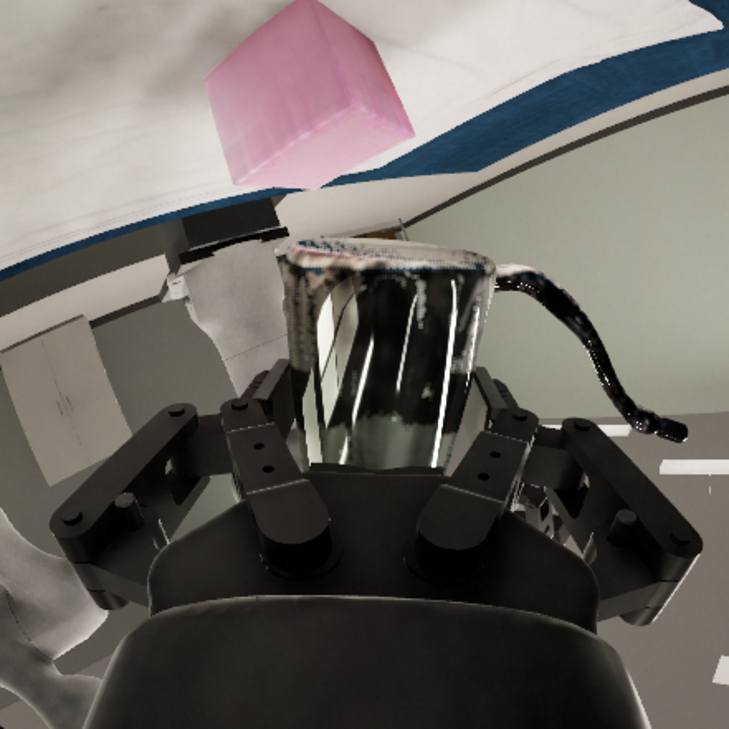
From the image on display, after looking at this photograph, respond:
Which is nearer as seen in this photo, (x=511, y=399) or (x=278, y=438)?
(x=278, y=438)

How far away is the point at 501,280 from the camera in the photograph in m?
0.114

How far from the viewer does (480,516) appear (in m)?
0.063

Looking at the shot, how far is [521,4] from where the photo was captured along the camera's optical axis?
159mm

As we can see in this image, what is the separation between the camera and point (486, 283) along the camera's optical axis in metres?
0.109

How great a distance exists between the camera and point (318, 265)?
103 millimetres

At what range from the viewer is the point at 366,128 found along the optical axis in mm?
160

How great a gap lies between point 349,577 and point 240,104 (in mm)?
190

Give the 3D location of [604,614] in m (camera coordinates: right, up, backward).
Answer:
(0.046, -0.050, -0.060)

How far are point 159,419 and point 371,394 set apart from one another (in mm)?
61

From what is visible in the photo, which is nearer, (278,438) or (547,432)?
(278,438)

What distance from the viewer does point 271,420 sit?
0.406 ft

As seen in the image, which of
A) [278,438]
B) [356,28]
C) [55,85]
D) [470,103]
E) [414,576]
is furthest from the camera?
[470,103]

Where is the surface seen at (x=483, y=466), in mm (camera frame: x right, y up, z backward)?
(25, -22, -80)

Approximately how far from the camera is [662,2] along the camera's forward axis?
0.467 ft

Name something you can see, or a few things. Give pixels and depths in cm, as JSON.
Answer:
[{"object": "pink cube", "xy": [268, 98], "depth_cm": 14.8}, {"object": "silver metal cup", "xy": [389, 377], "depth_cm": 10.9}]

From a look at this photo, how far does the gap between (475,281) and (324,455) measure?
71 mm

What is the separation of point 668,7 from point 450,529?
14.08 inches
